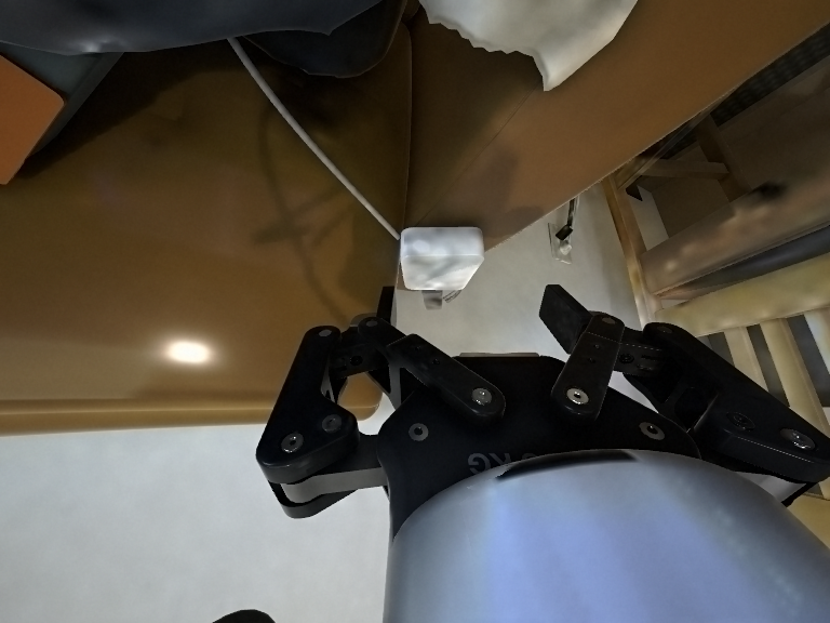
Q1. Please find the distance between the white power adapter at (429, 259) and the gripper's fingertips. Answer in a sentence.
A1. I estimate 2.6 inches.

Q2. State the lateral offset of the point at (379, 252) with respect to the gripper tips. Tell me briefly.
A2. About 2.5 inches left, I think.

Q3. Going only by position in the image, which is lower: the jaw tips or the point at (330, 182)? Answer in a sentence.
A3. In the image, the jaw tips appear lower than the point at (330, 182).

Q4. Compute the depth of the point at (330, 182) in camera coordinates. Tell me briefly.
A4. About 8.3 inches.

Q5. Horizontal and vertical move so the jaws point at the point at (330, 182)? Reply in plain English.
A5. 3.9 inches left and 2.2 inches up to line up with the point at (330, 182).

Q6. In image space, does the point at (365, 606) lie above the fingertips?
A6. No.

